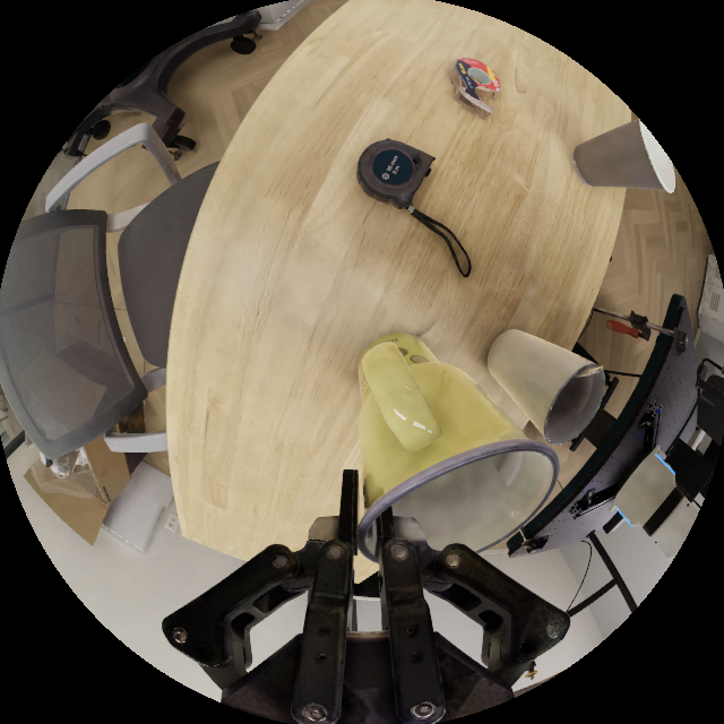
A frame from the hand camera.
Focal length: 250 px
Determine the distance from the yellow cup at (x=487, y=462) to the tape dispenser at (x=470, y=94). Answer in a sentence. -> Going straight from the yellow cup at (x=487, y=462) to the tape dispenser at (x=470, y=94) covers 35.2 cm.
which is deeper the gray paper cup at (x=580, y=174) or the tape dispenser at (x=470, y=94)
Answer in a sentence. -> Of the gray paper cup at (x=580, y=174) and the tape dispenser at (x=470, y=94), the one with the larger depth is the gray paper cup.
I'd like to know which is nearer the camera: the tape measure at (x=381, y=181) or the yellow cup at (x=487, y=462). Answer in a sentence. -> Weighing the tape measure at (x=381, y=181) against the yellow cup at (x=487, y=462) for camera distance, the nearer is the yellow cup.
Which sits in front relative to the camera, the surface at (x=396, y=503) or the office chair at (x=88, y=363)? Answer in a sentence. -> Between the office chair at (x=88, y=363) and the surface at (x=396, y=503), the nearer to the camera turns out to be the surface at (x=396, y=503).
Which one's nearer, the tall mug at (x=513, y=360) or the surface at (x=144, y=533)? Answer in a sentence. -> Comparing the tall mug at (x=513, y=360) and the surface at (x=144, y=533), the smaller distance from the camera belongs to the tall mug at (x=513, y=360).
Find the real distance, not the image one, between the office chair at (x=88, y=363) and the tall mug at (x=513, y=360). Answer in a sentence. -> The straight-line distance between the office chair at (x=88, y=363) and the tall mug at (x=513, y=360) is 73.4 cm.
